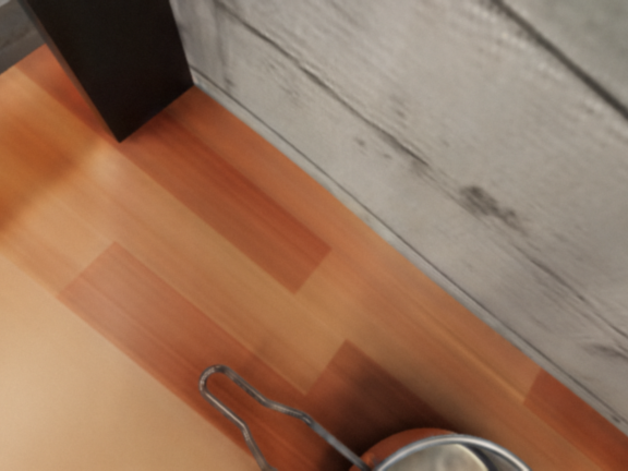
Determine whether pixel (212, 160) is positioned at a distance of less than 40 centimeters from the camera.

yep

Roughly how far is pixel (337, 221) from pixel (423, 37) in the actual scene, in cm?

10

how much behind pixel (502, 147) is pixel (482, 441)
Use cm.

5

need distance the silver container at (415, 444) to pixel (288, 388)
Use cm.

6

Tell me the distance from the viewpoint to the silver container at (415, 444). Use cm.

13

does pixel (337, 221) exceed 40 centimeters in distance from the camera

nope

Depth-wise, which is further back, pixel (288, 388) or pixel (347, 26)?

pixel (288, 388)

i need the depth for pixel (423, 37)
Use cm.

8

